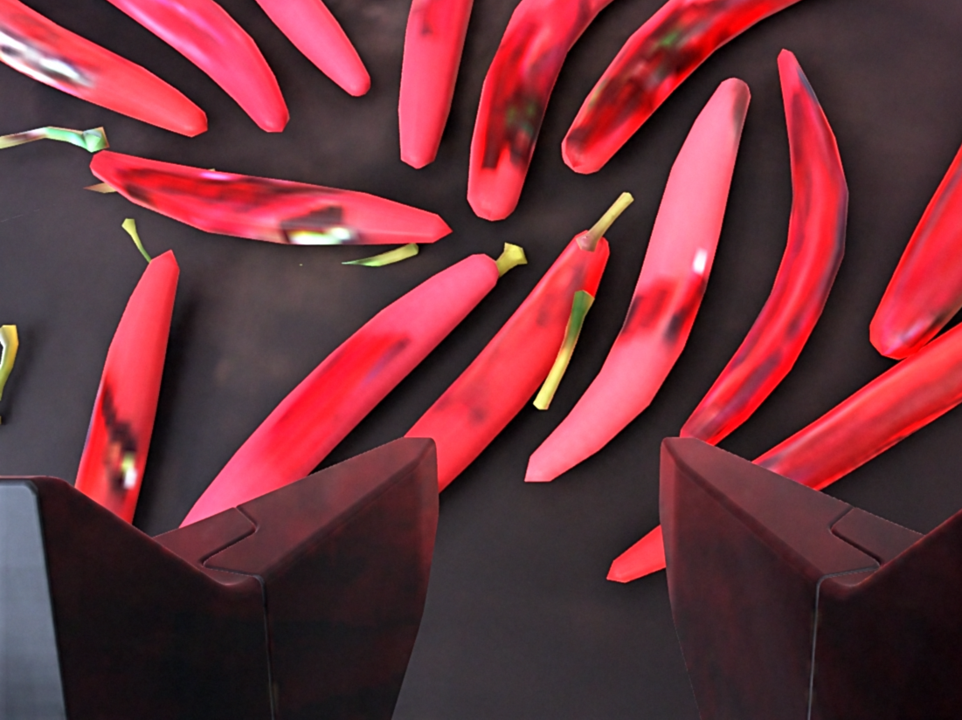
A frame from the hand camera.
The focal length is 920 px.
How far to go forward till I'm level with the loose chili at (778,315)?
9.6 cm
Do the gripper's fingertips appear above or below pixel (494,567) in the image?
above
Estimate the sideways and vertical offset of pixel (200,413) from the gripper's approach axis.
left by 8.6 cm, down by 2.9 cm
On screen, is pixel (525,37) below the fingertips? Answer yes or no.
no
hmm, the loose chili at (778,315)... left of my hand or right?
right
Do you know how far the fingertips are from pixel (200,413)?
13.9 cm
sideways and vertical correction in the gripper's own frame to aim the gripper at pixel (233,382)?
left by 7.9 cm, down by 2.3 cm
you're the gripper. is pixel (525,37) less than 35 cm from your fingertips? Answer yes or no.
yes
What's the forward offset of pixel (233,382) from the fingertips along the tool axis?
11.0 cm
